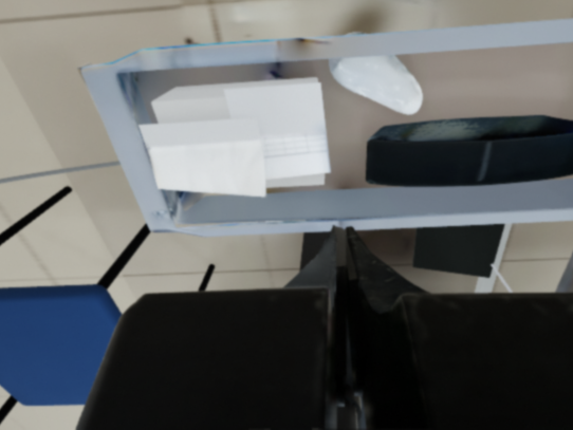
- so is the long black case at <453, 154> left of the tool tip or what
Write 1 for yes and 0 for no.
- 0
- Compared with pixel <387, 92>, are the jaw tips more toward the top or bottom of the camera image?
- Bottom.
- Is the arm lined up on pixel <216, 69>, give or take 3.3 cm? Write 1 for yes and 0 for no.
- 0
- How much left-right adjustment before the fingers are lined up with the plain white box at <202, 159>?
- Left: 8.1 cm.
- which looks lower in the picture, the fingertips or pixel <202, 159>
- The fingertips.
